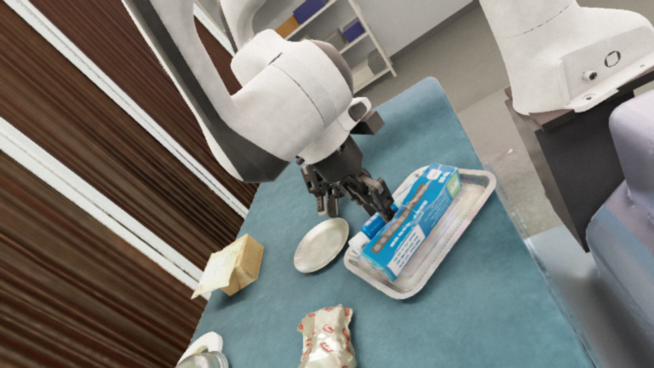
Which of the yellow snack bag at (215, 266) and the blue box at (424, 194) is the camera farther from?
yellow snack bag

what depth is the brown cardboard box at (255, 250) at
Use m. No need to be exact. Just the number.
0.80

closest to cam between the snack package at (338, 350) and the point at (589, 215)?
snack package at (338, 350)

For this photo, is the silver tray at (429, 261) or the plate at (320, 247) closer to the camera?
silver tray

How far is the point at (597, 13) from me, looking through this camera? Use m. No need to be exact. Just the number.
0.50

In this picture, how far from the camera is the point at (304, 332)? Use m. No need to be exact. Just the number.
0.49

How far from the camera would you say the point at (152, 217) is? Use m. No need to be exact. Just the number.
0.91

